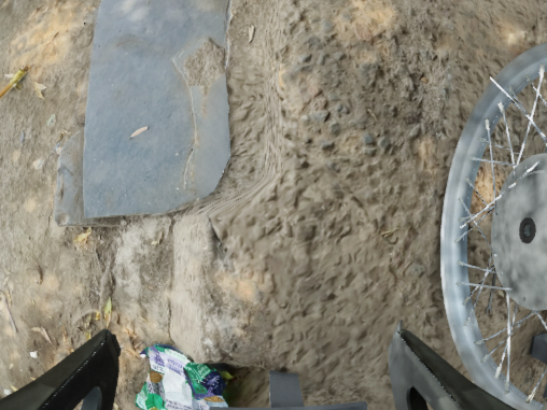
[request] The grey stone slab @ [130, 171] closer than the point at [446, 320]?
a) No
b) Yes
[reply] a
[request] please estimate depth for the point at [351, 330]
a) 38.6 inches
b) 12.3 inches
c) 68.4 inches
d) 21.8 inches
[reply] d
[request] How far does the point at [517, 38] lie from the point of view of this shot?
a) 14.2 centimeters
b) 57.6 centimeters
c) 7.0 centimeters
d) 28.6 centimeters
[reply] b
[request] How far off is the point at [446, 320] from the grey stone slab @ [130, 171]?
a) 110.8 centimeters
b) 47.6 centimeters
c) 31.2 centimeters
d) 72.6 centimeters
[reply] d
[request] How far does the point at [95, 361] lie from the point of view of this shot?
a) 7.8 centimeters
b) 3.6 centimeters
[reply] a
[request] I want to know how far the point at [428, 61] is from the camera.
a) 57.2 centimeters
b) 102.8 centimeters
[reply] a
